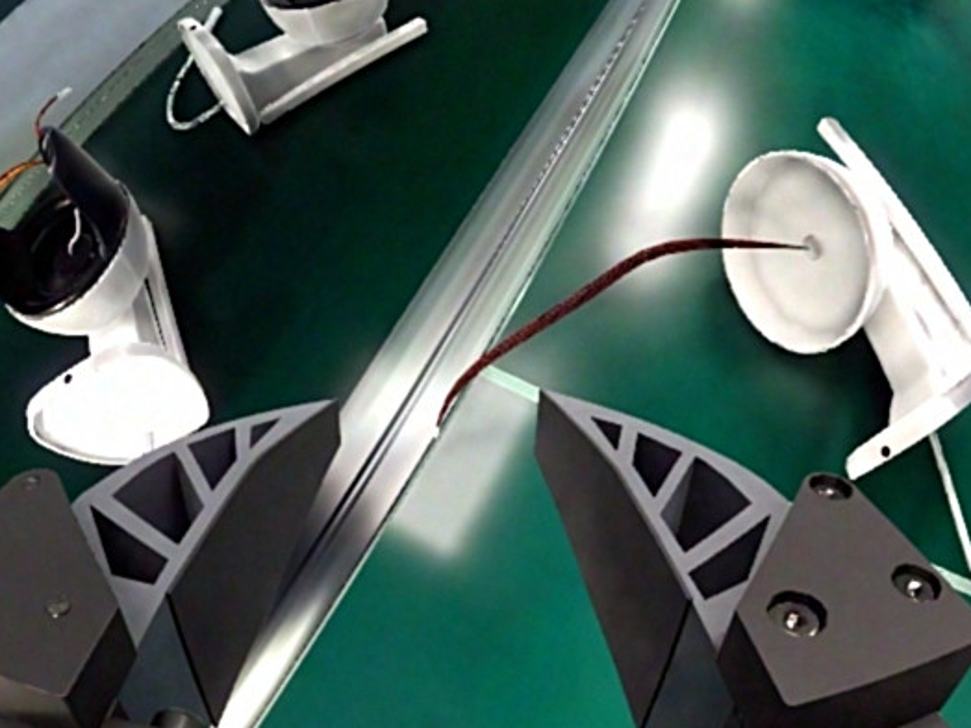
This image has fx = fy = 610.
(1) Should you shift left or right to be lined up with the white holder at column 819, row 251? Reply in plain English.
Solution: The white holder at column 819, row 251? right.
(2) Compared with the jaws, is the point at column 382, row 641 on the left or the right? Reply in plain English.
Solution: Left, as far as I can tell.
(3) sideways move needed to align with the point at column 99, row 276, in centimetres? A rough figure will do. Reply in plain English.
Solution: Should be 16 centimetres to the left.
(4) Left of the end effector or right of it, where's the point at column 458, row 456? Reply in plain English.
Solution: Easy: right.
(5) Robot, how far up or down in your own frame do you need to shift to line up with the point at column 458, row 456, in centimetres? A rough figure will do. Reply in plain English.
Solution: Should be 8 centimetres down.
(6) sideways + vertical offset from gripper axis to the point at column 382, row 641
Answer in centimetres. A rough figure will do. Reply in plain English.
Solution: It's 2 centimetres to the left and 14 centimetres down in the gripper's frame.
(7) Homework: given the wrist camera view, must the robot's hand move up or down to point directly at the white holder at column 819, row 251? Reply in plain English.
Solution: It's up.
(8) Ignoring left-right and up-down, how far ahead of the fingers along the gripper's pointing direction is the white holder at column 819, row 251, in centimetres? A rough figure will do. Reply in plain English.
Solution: 13 centimetres more.
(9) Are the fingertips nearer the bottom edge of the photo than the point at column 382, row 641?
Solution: No.
